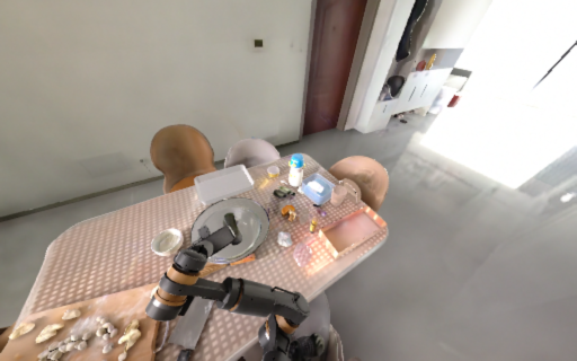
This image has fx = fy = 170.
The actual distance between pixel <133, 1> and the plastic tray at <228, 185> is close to 1.51m.
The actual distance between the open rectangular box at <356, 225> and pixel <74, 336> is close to 1.05m.
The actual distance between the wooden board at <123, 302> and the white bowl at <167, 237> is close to 0.24m.
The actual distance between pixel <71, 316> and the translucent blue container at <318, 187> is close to 0.99m.
